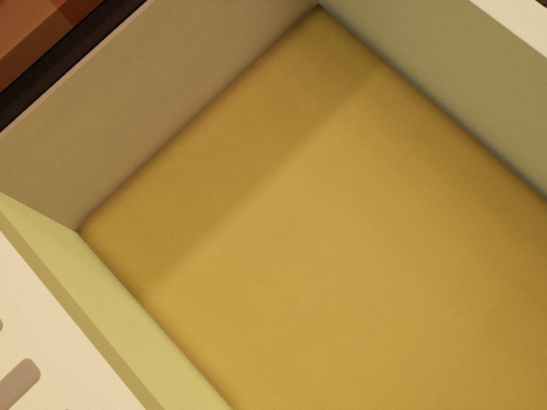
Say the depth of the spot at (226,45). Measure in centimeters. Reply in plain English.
The scene depth at the spot at (226,45) is 26.4 cm.

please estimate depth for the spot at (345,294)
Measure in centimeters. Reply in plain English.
The distance from the camera to the spot at (345,294) comes out to 26.1 cm.

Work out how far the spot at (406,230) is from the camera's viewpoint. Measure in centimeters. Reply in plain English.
Relative to the camera, the spot at (406,230) sits at a depth of 26.4 cm.

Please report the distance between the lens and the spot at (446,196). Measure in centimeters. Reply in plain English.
The spot at (446,196) sits 26.5 cm from the camera.

